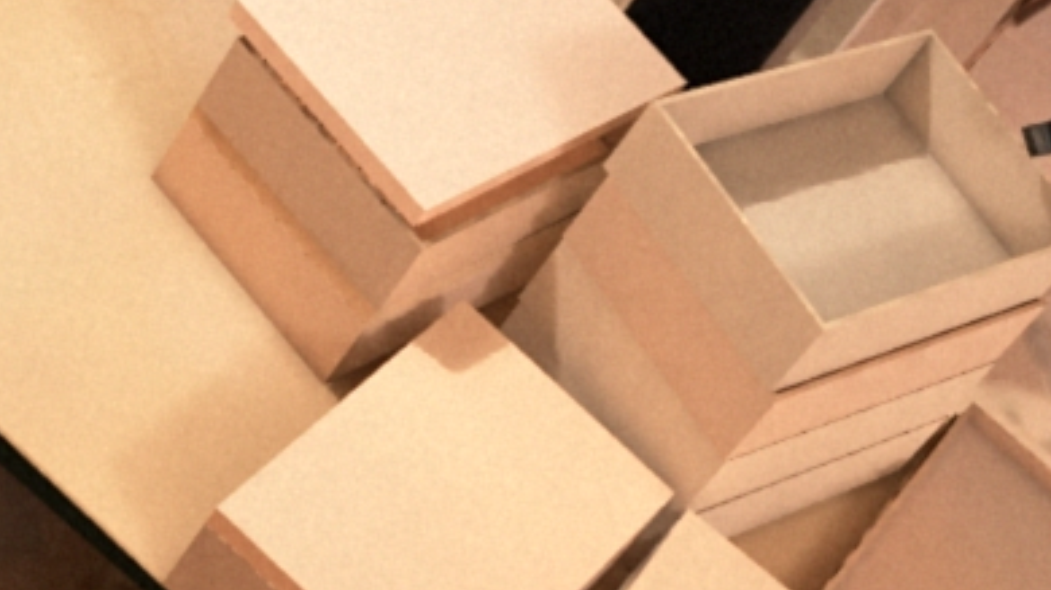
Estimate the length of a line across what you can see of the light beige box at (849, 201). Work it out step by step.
Actual size ≈ 26.0 cm
Endpoints: (755, 73), (944, 331)
Apparent size = √((944 - 755)² + (331 - 73)²) = 320 px
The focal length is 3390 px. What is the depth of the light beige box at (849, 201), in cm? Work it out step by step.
Distance from the camera = focal length × actual size / apparent size = 3390 × 26.0 / 320 = 275.4 cm
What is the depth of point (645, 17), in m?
3.48
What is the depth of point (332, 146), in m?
2.68
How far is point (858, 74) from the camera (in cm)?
286.9
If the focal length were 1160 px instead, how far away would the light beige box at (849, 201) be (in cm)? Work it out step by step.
Distance from the camera = focal length × actual size / apparent size = 1160 × 26.0 / 320 = 94.2 cm
